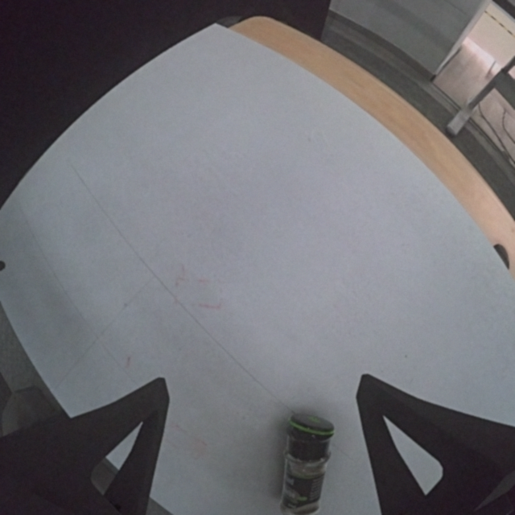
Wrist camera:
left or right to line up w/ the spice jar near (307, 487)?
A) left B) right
B

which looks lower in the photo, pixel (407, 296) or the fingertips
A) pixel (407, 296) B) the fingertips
B

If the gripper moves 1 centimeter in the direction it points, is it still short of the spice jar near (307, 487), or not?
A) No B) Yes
B

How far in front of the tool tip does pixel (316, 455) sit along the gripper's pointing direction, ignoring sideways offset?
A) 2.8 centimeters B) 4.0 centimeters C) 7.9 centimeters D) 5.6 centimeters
B

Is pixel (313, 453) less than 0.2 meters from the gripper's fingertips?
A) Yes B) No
A

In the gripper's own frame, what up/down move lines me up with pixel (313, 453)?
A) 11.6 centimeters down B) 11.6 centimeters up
A

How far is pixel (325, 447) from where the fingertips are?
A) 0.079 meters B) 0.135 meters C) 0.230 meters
B

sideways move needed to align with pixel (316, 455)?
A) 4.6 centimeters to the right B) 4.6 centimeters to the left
A

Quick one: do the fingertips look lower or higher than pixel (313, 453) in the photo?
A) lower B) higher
B

